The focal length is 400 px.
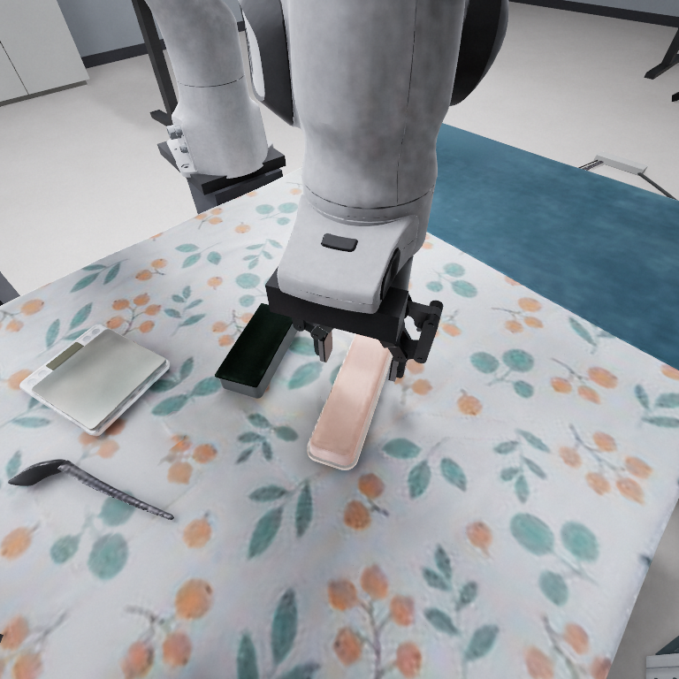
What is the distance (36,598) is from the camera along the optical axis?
1.036 ft

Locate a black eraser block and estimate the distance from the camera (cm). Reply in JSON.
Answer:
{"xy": [250, 371], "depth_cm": 42.2}

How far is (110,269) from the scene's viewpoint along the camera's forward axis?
577mm

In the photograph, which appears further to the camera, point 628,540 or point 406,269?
point 628,540

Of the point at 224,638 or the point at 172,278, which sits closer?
the point at 224,638

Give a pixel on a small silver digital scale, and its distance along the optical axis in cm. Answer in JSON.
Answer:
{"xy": [67, 384], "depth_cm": 42.8}

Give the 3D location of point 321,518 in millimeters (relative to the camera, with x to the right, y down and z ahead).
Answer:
(-16, 156, 352)

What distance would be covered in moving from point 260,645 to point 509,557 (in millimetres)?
205

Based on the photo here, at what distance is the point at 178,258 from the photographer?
1.938ft

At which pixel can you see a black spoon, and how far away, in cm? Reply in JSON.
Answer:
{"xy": [34, 476], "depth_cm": 37.3}

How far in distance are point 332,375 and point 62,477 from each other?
277 mm

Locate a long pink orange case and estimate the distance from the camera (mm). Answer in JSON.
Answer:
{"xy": [343, 404], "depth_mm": 401}

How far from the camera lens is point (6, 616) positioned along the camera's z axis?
0.309 meters

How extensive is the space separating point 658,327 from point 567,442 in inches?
8.79

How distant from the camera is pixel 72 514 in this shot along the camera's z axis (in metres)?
0.357

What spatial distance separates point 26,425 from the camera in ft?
1.362

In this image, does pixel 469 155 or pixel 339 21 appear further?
pixel 469 155

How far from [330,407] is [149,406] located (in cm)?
19.4

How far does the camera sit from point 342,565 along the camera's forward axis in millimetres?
328

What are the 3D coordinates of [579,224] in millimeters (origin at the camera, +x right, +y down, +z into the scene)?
(377, -181, 634)

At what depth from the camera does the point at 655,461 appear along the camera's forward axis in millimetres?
381
